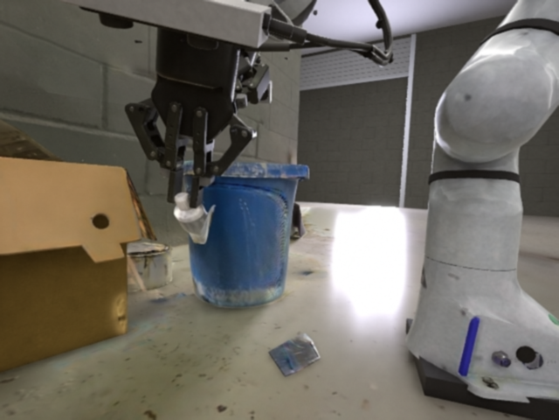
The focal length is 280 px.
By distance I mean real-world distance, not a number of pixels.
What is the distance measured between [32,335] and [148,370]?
0.543 feet

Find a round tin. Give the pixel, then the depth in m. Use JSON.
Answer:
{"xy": [147, 268], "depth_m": 0.662}

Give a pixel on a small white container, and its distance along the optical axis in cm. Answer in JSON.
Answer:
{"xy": [196, 225], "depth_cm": 33.0}

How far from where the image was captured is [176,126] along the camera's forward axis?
28.0 cm

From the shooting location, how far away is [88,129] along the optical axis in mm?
830

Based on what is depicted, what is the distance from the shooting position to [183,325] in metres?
0.508

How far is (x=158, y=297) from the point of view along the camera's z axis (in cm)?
63.3

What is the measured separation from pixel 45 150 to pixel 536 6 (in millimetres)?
645

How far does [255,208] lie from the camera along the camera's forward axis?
54.2 centimetres

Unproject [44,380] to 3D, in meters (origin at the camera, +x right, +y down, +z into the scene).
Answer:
(-0.295, 0.213, 0.357)

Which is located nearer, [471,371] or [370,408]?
[370,408]

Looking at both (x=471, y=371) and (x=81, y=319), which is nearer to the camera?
(x=471, y=371)

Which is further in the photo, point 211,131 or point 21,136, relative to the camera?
point 21,136

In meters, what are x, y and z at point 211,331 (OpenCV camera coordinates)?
(-0.117, 0.210, 0.493)

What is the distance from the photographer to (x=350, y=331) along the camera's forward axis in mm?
512

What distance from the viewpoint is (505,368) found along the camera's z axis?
0.348m

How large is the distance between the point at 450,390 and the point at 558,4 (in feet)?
1.488

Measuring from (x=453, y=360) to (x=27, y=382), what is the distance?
0.533m

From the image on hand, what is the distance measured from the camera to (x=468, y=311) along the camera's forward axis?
0.355m
